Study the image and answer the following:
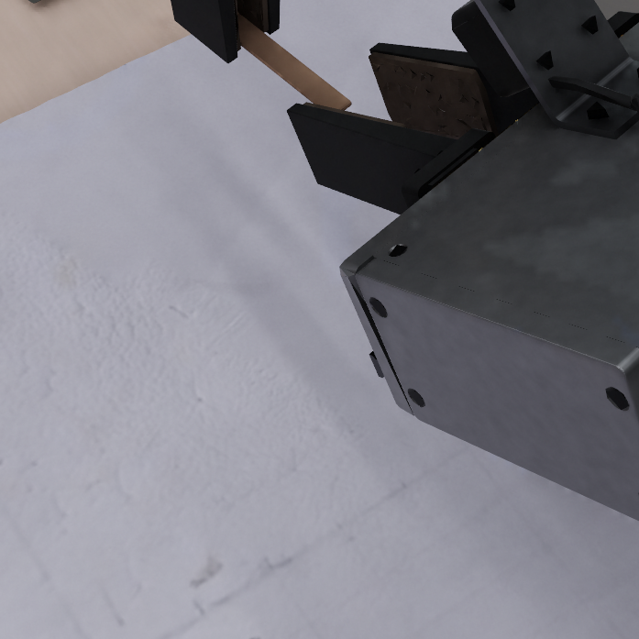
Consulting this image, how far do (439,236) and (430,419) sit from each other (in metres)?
0.045

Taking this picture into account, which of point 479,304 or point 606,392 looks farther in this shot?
point 479,304

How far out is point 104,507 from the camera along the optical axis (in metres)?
0.425

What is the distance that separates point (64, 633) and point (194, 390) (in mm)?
86

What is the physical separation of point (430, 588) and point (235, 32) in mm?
177

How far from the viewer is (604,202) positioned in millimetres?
294

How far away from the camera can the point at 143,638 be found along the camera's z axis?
0.403 m

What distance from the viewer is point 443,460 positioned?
43.3 centimetres

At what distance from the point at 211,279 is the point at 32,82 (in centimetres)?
13.0

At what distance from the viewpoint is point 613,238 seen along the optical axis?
28.2 centimetres

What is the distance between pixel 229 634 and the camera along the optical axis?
40.3cm

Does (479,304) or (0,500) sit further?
(0,500)

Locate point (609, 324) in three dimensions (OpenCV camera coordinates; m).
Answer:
(0.054, 0.001, 0.261)

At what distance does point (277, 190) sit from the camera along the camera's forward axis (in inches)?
19.26

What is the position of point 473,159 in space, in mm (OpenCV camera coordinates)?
(36, -37, 327)

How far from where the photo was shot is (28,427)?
0.439m

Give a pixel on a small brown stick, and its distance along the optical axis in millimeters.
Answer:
[283,60], 437 millimeters

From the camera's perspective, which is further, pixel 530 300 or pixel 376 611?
pixel 376 611
